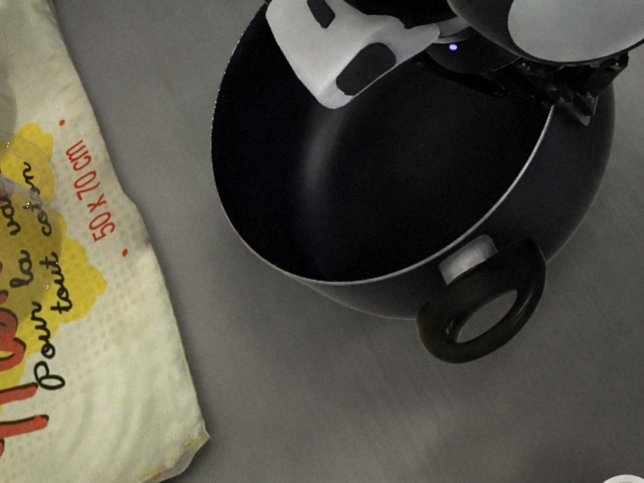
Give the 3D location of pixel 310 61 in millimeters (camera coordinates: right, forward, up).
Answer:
(-5, 742, 84)

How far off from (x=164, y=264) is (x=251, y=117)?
19.7 cm

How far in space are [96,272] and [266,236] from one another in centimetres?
25.6

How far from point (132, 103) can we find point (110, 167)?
60mm

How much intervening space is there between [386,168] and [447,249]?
0.606 feet

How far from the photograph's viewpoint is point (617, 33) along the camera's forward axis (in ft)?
1.935

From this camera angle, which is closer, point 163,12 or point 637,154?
point 637,154

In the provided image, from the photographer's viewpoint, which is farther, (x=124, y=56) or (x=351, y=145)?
(x=124, y=56)

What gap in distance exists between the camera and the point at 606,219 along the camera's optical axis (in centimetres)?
102.4

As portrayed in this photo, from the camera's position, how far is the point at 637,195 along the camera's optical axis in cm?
101.9

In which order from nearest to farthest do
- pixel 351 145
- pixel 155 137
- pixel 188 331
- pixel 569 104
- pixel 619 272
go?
1. pixel 569 104
2. pixel 619 272
3. pixel 351 145
4. pixel 188 331
5. pixel 155 137

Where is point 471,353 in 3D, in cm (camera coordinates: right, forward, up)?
(7.9, 83.6, -5.9)

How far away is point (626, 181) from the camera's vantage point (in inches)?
40.44

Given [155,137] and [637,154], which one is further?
[155,137]

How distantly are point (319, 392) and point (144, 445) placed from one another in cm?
14.1

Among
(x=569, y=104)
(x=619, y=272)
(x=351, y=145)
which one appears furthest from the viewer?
(x=351, y=145)

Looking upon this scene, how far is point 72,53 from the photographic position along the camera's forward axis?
1334 millimetres

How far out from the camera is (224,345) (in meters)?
1.136

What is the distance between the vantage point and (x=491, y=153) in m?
1.009

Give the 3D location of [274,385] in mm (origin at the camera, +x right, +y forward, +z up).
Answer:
(-33, 1102, -100)

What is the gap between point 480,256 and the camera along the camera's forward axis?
0.871 metres

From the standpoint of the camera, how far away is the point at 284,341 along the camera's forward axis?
1.112 meters

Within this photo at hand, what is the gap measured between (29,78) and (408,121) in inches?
16.67
